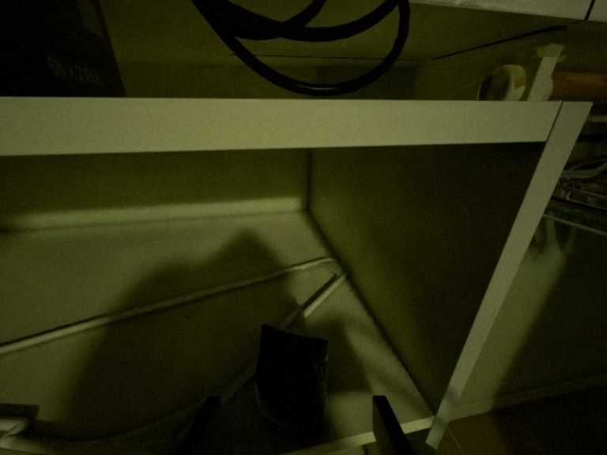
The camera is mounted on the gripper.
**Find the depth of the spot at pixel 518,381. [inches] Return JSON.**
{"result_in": 40.3}

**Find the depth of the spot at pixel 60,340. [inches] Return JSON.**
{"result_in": 8.3}

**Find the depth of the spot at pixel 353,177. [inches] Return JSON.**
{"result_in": 10.2}

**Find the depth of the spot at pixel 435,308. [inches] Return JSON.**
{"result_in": 5.9}

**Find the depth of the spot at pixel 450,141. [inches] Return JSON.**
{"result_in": 3.1}

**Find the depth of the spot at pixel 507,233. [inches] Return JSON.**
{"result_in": 4.0}

